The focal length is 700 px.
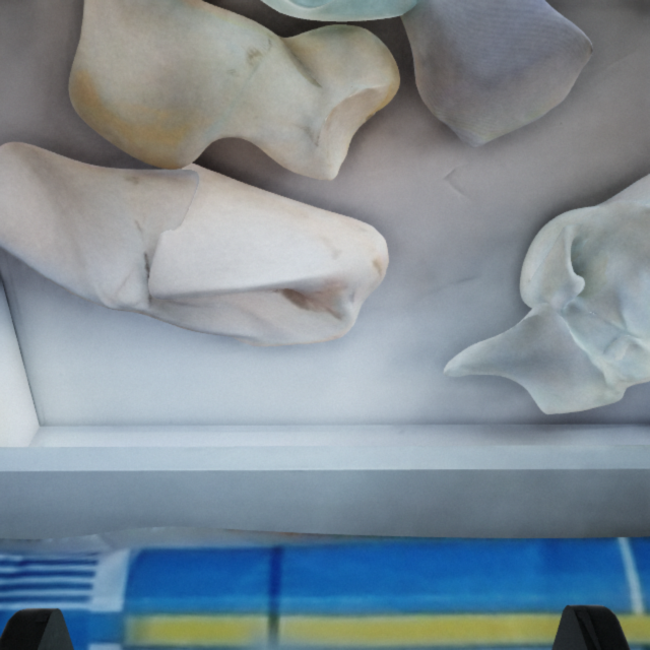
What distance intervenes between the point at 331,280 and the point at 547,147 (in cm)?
13.0

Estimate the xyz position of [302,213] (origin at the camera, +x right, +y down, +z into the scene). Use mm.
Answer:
(-11, -55, 345)

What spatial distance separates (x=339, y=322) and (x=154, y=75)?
14.0 cm

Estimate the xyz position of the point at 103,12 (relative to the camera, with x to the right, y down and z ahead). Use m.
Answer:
(-0.091, -0.128, 0.287)

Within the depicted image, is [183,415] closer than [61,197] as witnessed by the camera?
No

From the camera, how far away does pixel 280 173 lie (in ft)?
1.16

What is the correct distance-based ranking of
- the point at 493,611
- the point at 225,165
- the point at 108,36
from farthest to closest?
1. the point at 225,165
2. the point at 108,36
3. the point at 493,611

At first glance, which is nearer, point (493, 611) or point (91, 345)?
point (493, 611)

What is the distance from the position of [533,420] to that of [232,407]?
7.33 inches

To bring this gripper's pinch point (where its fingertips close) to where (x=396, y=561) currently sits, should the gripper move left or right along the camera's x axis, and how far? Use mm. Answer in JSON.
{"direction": "right", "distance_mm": 21}

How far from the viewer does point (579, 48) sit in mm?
285

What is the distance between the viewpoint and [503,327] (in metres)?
0.40

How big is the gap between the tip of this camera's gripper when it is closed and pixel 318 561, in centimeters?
6.7

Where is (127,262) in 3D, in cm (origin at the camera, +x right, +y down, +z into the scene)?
(-9.1, -2.9, 32.2)

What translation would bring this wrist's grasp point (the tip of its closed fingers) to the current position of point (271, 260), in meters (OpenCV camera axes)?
(-0.022, -0.075, 0.198)

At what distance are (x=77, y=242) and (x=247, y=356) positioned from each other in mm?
122

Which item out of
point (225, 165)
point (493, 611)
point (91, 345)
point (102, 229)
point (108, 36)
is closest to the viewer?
point (493, 611)

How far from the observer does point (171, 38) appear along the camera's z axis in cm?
29.0

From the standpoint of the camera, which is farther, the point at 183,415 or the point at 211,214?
the point at 183,415

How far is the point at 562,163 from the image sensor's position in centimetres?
35.2

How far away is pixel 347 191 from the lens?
0.36 m

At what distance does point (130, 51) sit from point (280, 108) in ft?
0.22

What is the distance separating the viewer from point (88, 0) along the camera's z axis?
28.9cm

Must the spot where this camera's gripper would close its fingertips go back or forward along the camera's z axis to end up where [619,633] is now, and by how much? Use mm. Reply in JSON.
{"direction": "back", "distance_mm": 20}

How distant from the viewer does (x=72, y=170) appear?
327 millimetres

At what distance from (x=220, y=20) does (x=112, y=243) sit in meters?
0.11

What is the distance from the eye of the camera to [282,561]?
0.603ft
